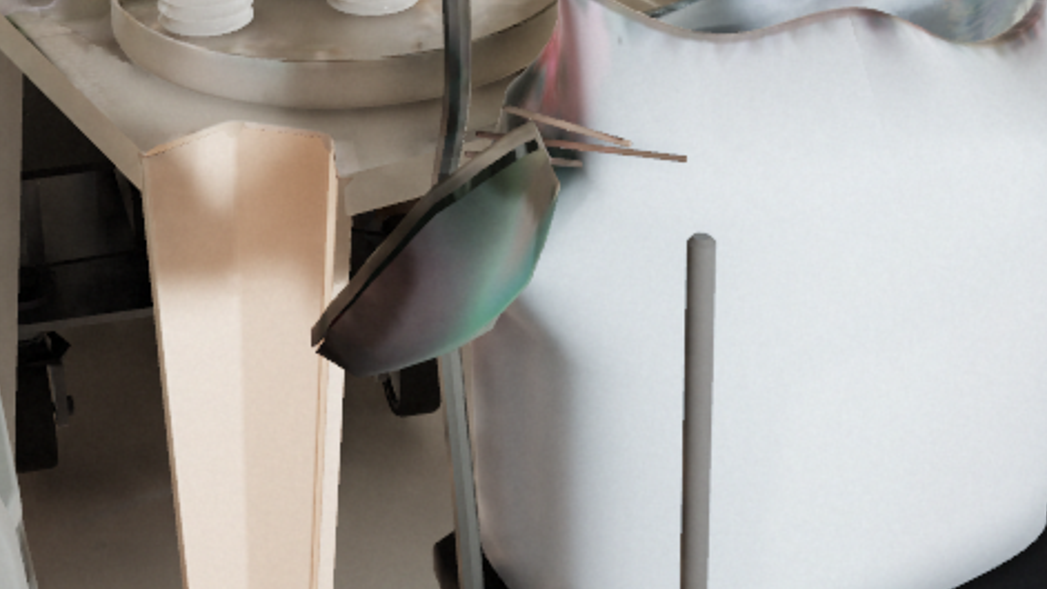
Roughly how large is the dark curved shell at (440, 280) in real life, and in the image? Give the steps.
True span ≈ 16.6 cm
Edges: (356, 377), (550, 155)
Span in the image = √((550 − 356)² + (377 − 155)²) = 295 px
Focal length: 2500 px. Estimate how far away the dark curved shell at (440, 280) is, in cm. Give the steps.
Distance from the camera = focal length × true span ÷ span in the image = 2500 × 16.6 ÷ 295 = 140.7 cm
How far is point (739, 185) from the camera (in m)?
1.51
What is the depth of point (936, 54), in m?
1.57
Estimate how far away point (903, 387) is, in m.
1.61
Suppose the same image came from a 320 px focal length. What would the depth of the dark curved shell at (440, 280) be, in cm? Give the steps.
Distance from the camera = focal length × true span ÷ span in the image = 320 × 16.6 ÷ 295 = 18.0 cm
